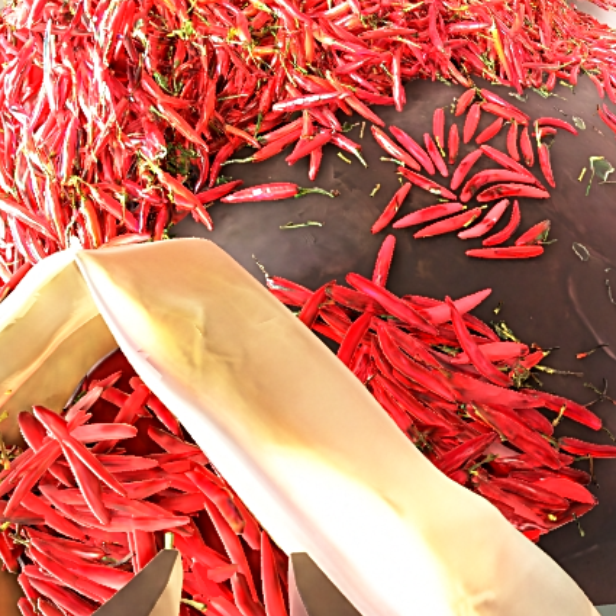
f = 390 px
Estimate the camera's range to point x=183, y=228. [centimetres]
Approximately 53.7 cm.
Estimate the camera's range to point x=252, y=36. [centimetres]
Approximately 49.8 cm.
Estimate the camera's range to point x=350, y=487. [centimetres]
Approximately 15.4 cm.
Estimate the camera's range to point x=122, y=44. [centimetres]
Approximately 39.4 cm.
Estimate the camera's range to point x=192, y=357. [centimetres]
Approximately 19.6 cm.
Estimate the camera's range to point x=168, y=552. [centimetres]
Approximately 7.4 cm.
